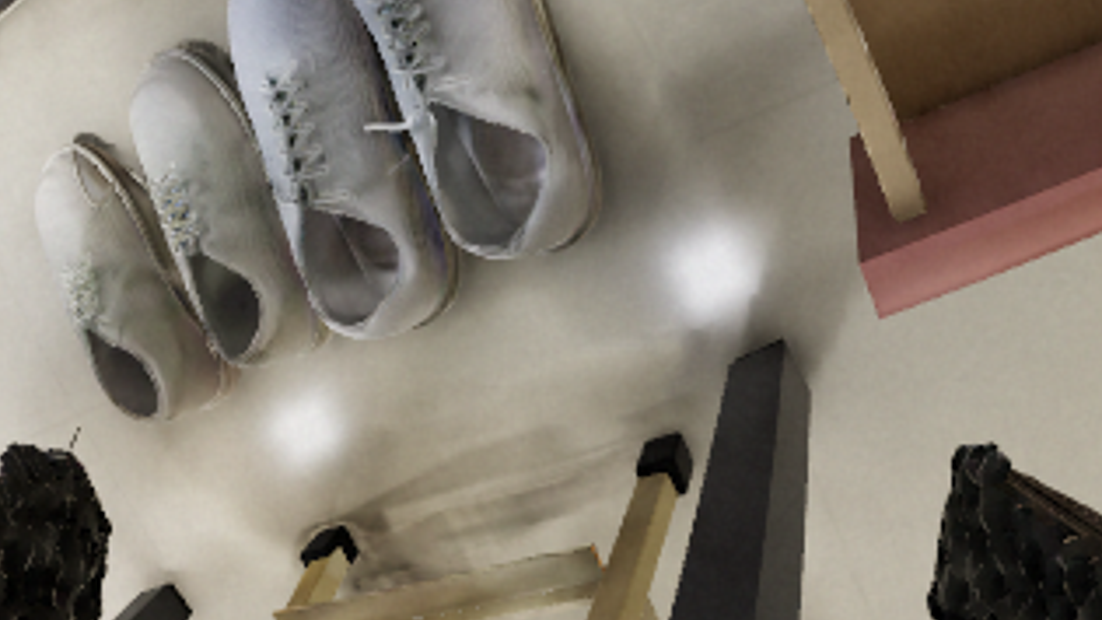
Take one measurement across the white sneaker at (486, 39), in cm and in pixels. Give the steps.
True span ~ 10.9 cm
Edge pixels: (388, 72), (552, 17)
Span in pixels = sqrt((552 - 388)**2 + (72 - 17)**2) = 173 px
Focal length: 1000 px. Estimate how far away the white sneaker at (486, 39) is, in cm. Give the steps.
Distance = focal length * true span / span in pixels = 1000 * 10.9 / 173 = 63.0 cm
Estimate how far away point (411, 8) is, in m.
0.583
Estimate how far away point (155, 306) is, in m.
0.731
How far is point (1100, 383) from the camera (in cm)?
60.9
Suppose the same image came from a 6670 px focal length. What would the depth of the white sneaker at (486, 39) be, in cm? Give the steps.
Distance = focal length * true span / span in pixels = 6670 * 10.9 / 173 = 420.2 cm
